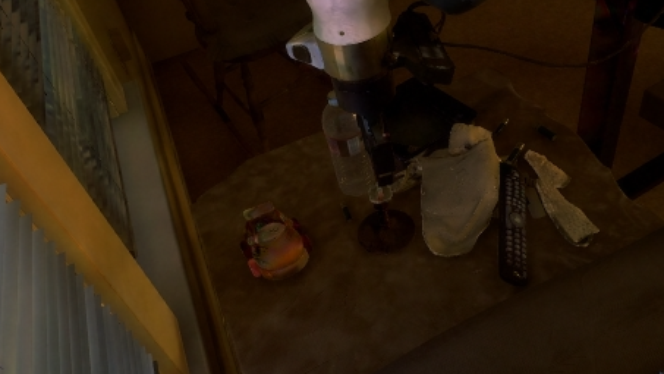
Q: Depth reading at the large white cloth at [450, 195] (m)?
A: 0.888
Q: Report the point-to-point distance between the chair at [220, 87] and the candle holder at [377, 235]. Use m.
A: 1.385
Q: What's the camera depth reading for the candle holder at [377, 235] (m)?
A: 0.894
